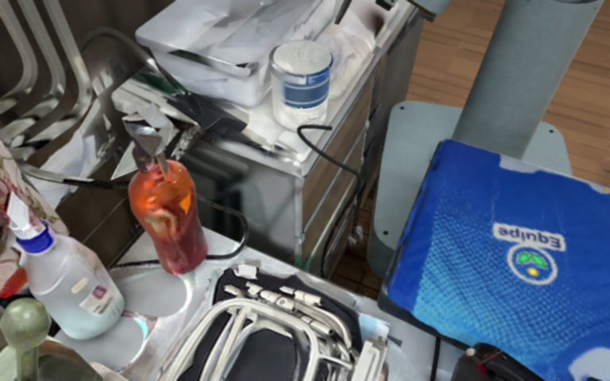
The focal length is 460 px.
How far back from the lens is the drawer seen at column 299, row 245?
0.897 m.

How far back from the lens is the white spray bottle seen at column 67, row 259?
0.488 m.

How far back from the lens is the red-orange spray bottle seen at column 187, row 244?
0.600 m.

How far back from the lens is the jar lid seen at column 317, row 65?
0.651 m.

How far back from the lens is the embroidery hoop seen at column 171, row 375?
0.482 m.

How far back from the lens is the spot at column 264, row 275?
0.593 m.

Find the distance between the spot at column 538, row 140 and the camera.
1.301 m.

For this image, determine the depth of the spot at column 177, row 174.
0.536 m.

